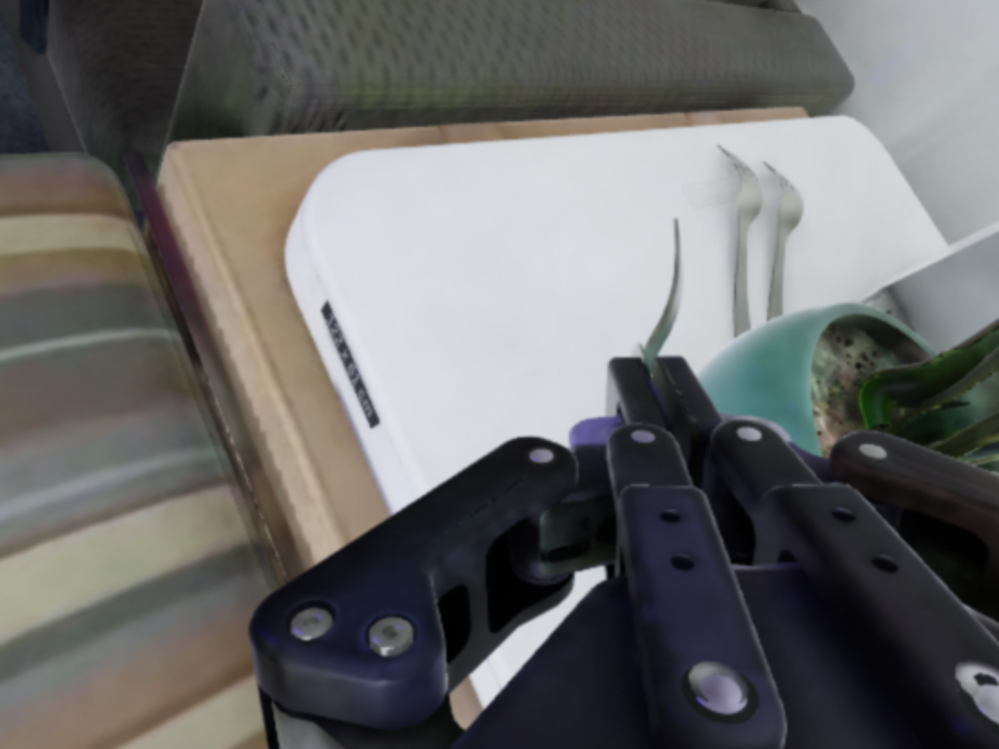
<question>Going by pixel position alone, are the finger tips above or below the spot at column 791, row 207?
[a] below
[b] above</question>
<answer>a</answer>
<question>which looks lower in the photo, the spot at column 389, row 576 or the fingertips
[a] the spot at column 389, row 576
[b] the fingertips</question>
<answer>a</answer>
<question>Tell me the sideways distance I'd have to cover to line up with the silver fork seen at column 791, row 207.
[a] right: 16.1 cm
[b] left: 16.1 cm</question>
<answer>a</answer>
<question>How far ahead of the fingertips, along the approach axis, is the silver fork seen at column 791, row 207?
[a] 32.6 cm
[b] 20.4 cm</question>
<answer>a</answer>
